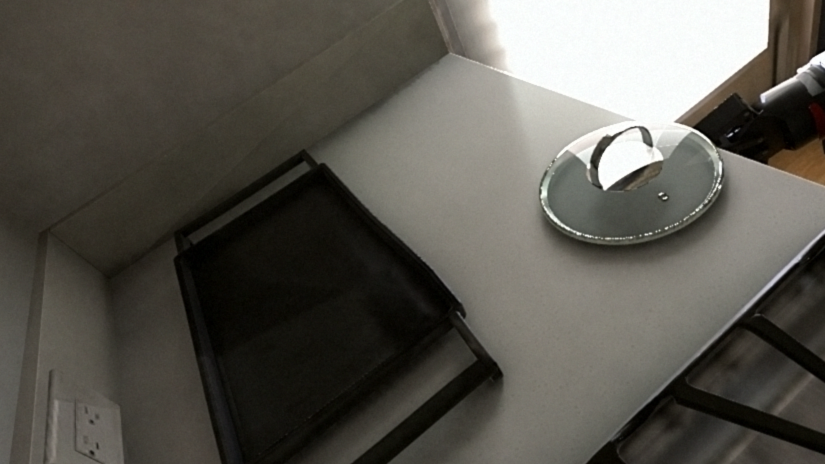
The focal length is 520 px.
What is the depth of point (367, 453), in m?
0.390
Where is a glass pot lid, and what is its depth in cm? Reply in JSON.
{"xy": [624, 189], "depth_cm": 48.6}
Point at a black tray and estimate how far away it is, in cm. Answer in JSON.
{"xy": [319, 256], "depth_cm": 59.8}
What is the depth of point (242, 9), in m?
0.709
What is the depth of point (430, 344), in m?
0.458
